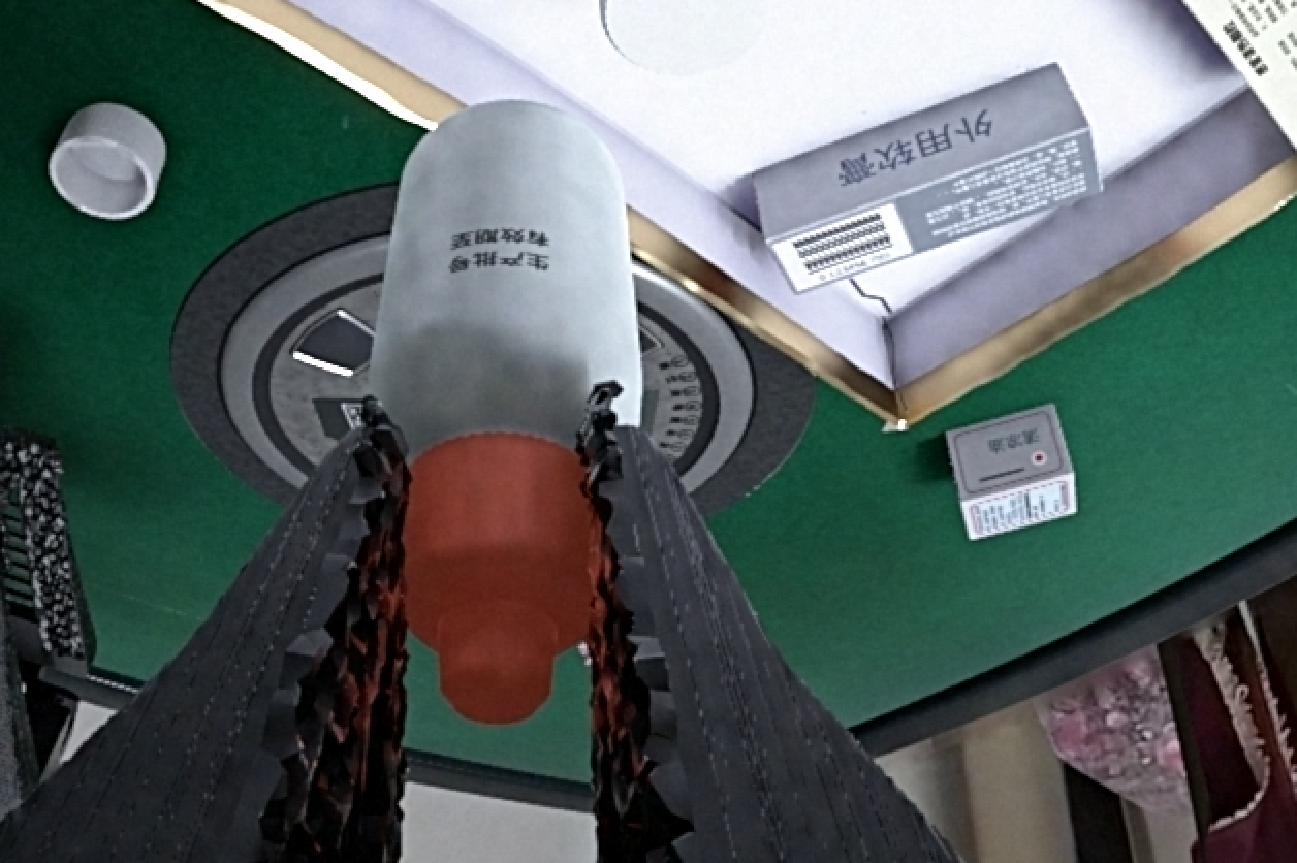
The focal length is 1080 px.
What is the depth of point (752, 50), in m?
0.259
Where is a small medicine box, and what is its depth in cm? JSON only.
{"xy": [1010, 451], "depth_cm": 37.9}
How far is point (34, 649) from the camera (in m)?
0.299
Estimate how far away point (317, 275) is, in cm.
32.6
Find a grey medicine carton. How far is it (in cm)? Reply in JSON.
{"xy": [882, 205], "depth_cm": 26.2}
